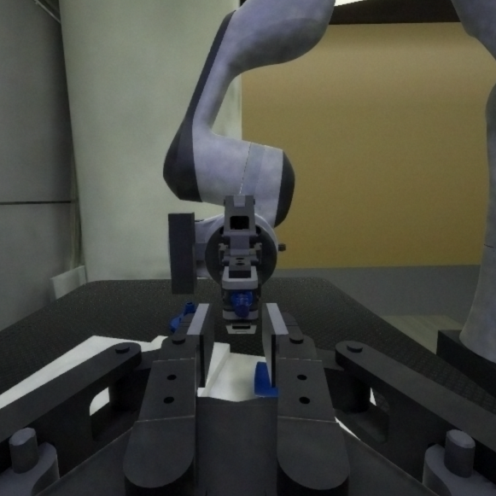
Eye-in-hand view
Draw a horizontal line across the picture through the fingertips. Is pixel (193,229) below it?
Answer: no
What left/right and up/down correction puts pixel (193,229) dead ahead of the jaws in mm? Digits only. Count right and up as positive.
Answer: [-50, 23]
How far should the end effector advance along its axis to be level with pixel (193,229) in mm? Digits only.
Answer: 203
